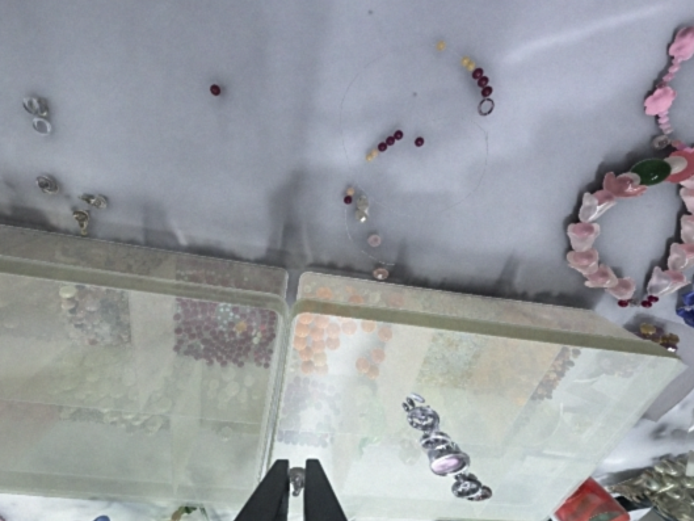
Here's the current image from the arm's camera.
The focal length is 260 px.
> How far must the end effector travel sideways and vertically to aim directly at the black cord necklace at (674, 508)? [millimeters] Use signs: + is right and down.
+290, +160
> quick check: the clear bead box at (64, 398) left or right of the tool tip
left
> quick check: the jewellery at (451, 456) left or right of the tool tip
right
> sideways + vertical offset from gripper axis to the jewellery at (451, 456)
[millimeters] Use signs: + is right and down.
+67, +35
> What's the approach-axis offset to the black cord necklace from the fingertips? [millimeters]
105
